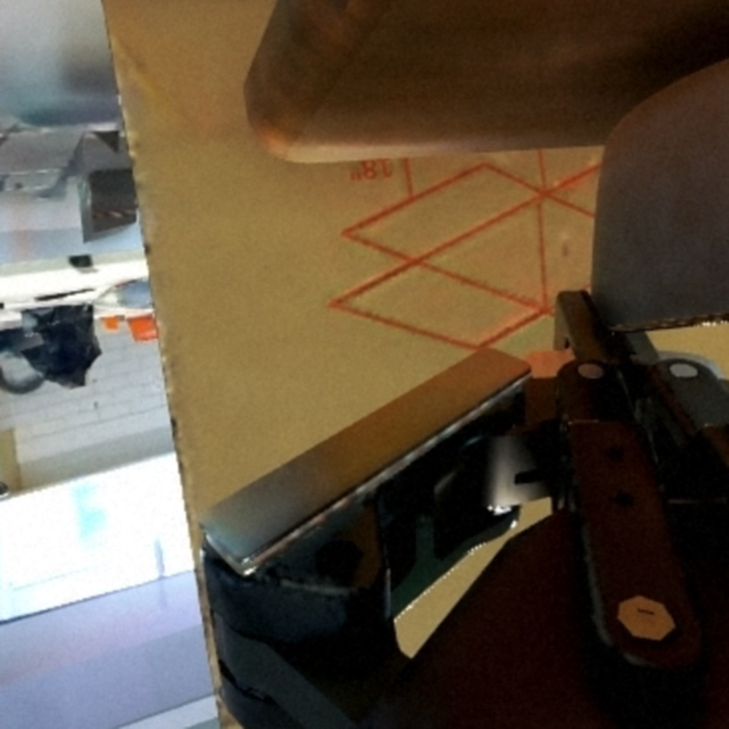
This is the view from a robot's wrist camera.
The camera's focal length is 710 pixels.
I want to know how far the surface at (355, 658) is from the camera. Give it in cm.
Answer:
8.7 cm
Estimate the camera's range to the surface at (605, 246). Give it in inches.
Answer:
5.8 in
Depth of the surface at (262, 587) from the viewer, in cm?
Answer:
8.7 cm
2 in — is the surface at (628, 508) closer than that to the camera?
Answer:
nope
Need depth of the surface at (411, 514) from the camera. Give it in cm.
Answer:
10.9 cm
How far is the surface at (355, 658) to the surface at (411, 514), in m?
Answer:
0.025 m
